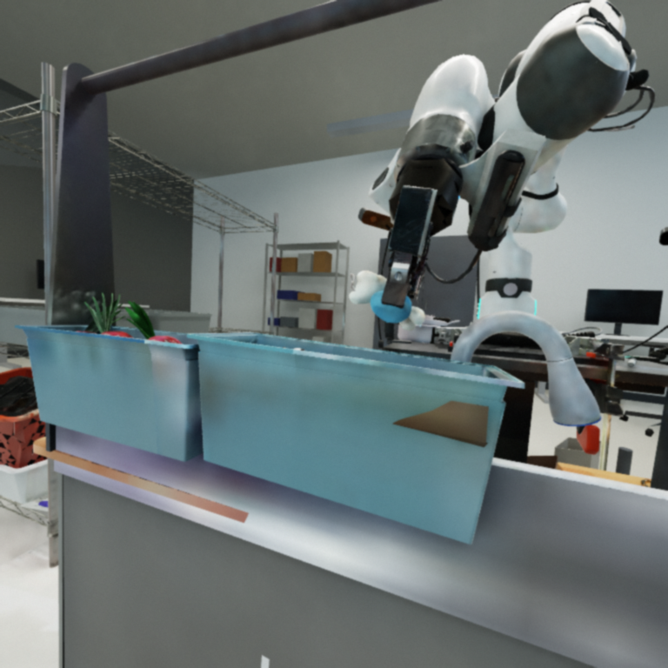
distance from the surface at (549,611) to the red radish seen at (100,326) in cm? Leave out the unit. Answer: 52.7
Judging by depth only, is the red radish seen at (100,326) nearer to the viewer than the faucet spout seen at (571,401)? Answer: no
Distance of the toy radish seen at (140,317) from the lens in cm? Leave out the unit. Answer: 35.1
